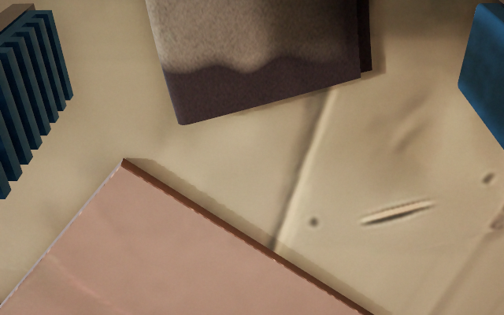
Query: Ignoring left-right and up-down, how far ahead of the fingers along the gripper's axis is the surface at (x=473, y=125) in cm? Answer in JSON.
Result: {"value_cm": 2.5}
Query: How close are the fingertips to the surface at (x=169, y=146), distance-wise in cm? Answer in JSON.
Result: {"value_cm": 5.1}
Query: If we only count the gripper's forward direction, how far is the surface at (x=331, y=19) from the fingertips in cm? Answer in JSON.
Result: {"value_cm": 2.1}
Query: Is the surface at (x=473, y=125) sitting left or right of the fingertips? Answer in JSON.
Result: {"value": "right"}
